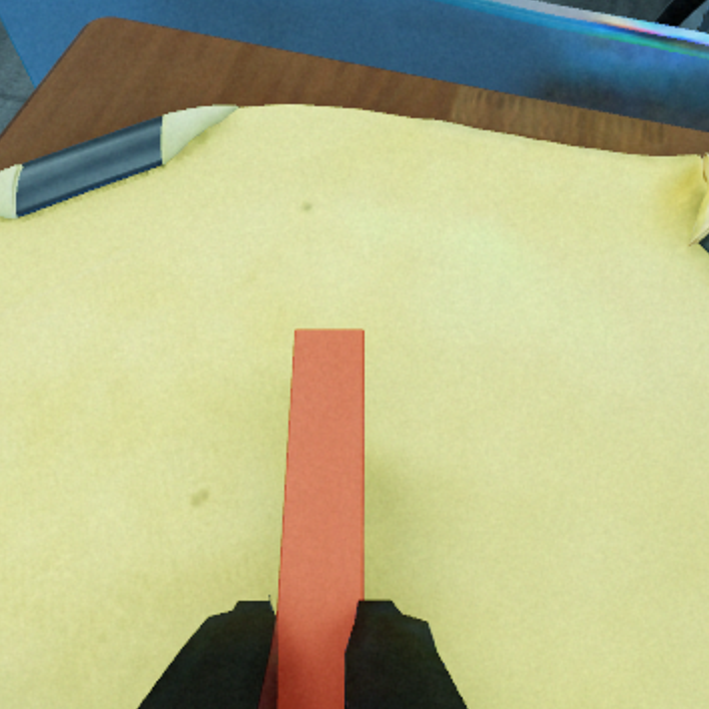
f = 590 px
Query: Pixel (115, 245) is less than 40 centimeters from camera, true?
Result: yep
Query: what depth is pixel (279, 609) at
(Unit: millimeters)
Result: about 83 millimeters
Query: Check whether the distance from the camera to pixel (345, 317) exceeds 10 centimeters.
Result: yep
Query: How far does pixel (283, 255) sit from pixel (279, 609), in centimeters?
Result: about 12.2 centimeters
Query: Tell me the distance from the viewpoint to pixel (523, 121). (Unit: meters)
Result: about 0.225 meters
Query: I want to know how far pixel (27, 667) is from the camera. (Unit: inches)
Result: about 4.6 inches
